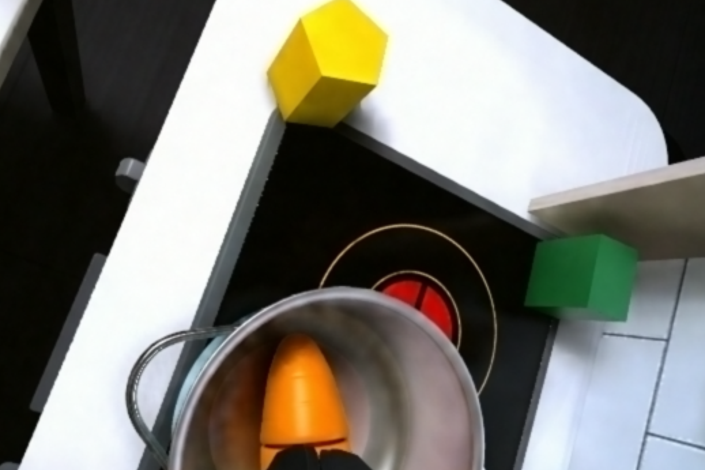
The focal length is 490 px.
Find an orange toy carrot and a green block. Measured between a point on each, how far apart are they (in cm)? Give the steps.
Orange toy carrot: at (309, 421), depth ≈ 18.8 cm
Green block: at (572, 263), depth ≈ 25.0 cm
Offset in the image plane ≈ 14.9 cm
Depth offset = 25.0 − 18.8 = 6.2 cm
Straight-line distance = √(offset in the image plane² + depth offset²) = √(14.9² + 6.2²) = 16.1 cm
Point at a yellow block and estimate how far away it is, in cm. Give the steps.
Position in the image: (327, 66)
Opposite edges: (289, 34), (360, 100)
Span in the image = √((360 − 289)² + (100 − 34)²) = 97 px
True span ≈ 3.9 cm
Depth = focal length × true span ÷ span in the image = 490 × 3.9 ÷ 97 = 19.7 cm
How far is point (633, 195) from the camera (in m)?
0.23
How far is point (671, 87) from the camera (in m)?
1.15
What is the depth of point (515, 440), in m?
0.27
